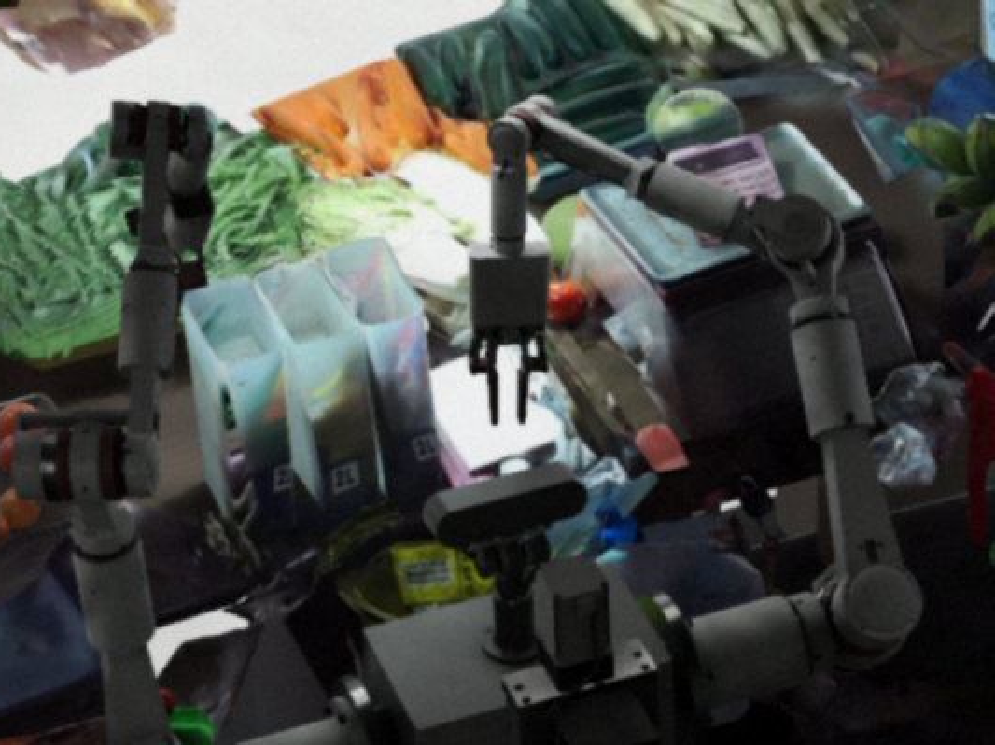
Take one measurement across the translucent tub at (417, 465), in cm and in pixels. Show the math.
Real span ≈ 29.3 cm
Edges: (360, 239), (426, 492)
Span in pixels = √((426 − 360)² + (492 − 239)²) = 261 px
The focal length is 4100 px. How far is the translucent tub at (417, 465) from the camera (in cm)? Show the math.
Distance from the camera = focal length × real span ÷ span in pixels = 4100 × 29.3 ÷ 261 = 460.3 cm
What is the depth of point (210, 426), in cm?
453.7
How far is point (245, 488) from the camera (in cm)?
451.1
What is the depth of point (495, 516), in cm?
394.9
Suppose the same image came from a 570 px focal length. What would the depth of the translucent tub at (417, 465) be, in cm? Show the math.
Distance from the camera = focal length × real span ÷ span in pixels = 570 × 29.3 ÷ 261 = 64.0 cm
